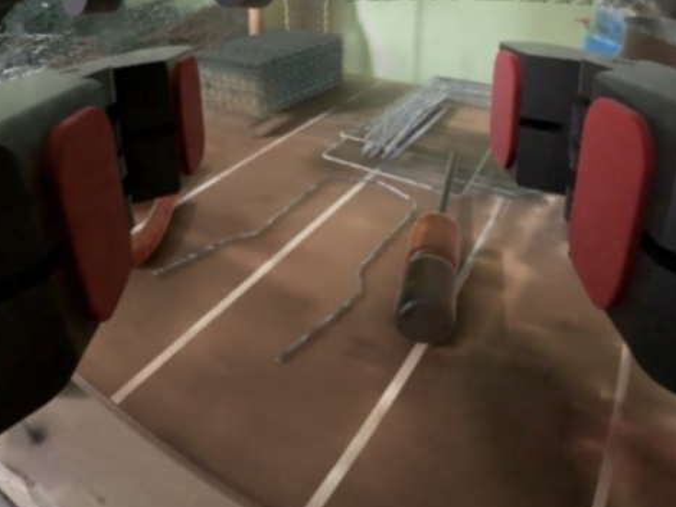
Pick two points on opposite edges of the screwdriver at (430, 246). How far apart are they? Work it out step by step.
Physical size ≈ 2.6 cm
Edge pixels: (408, 245), (459, 249)
Size in pixels = √((459 − 408)² + (249 − 245)²) = 51 px
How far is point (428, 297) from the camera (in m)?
0.204
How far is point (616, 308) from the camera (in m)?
0.075
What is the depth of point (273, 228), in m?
0.295
